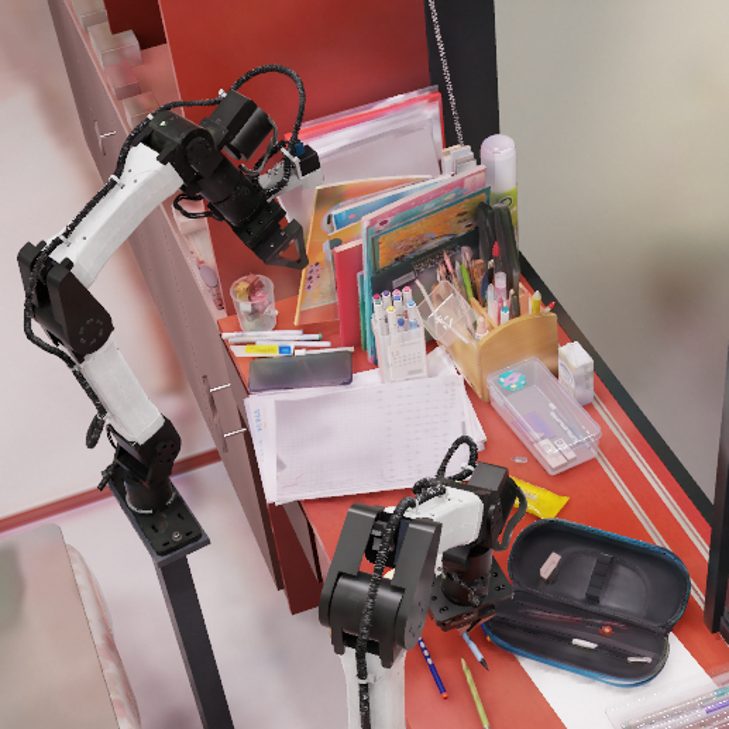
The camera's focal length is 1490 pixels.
Input: In the real world, how wide is the clear plastic storage box at (546, 426)?
A. 0.09 m
B. 0.05 m
C. 0.02 m
D. 0.01 m
Output: A. 0.09 m
Input: distance from camera to the zip pencil case at (564, 581)?
A. 3.89 m
B. 1.91 m
Output: B. 1.91 m
Input: What depth would a depth sensor at the camera report for the clear plastic storage box at (546, 426)?
A. 4.03 m
B. 7.92 m
C. 2.06 m
Output: C. 2.06 m
